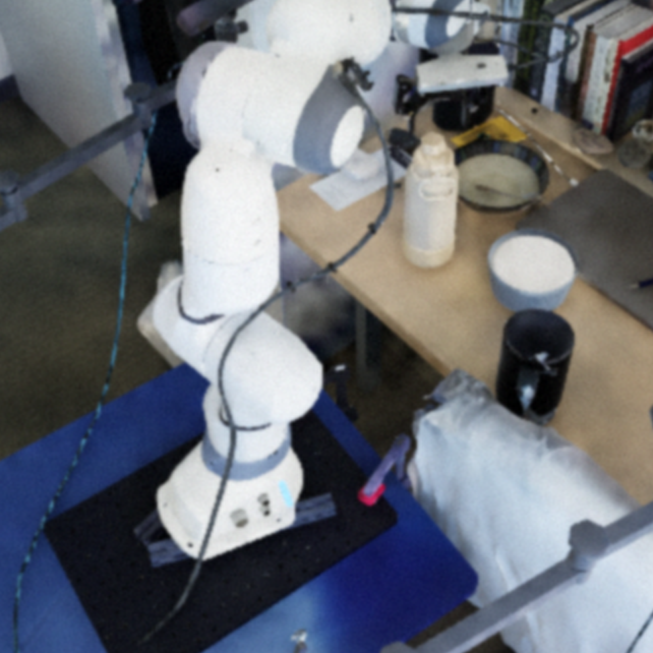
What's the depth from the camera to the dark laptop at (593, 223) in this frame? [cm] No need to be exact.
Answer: 183 centimeters
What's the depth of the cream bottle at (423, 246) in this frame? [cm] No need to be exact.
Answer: 175 centimeters
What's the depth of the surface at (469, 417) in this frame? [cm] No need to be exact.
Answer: 141 centimeters
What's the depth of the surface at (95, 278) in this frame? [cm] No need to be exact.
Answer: 286 centimeters
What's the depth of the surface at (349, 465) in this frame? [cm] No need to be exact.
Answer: 155 centimeters
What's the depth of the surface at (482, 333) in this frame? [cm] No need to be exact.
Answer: 169 centimeters
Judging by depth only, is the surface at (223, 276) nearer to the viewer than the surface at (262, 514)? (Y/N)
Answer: Y
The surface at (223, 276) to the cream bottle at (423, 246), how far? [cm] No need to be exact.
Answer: 73 centimeters
